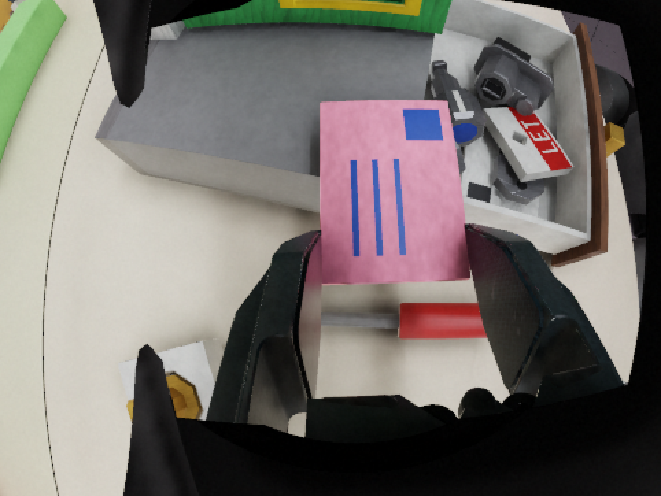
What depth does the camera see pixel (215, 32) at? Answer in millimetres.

158 millimetres or so.

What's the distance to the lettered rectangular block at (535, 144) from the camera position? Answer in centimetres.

Depth: 16.1 centimetres.

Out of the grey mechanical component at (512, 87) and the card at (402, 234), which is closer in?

The card sits closer.

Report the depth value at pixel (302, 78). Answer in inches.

5.8 inches, roughly.

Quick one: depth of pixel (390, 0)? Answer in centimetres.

Somewhere near 13.3 centimetres.

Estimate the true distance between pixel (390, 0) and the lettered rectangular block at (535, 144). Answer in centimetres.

Around 10.2 centimetres, point to point.

